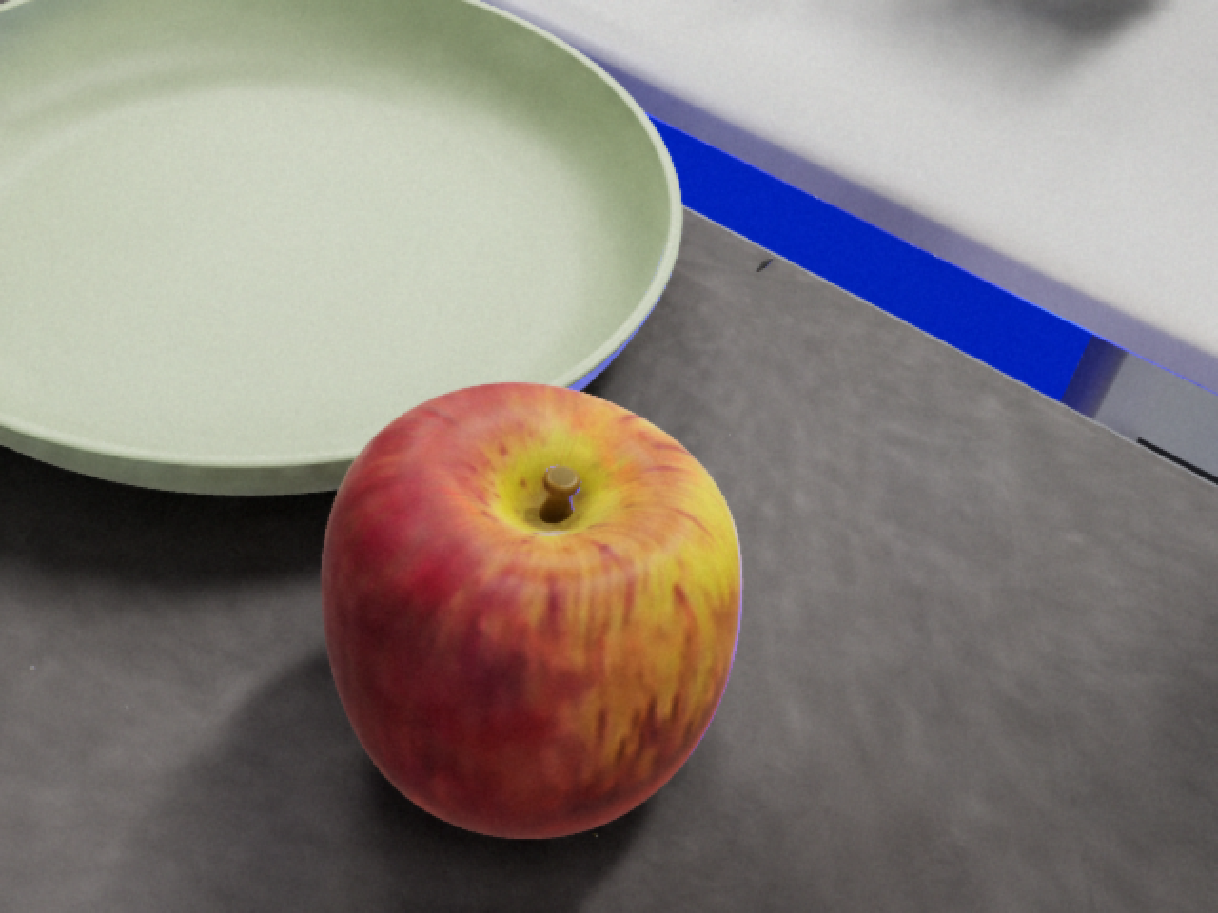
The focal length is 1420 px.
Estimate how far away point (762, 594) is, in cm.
29.3
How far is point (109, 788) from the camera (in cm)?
24.5
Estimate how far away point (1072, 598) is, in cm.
30.3
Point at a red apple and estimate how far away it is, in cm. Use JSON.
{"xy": [606, 590], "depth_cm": 20.6}
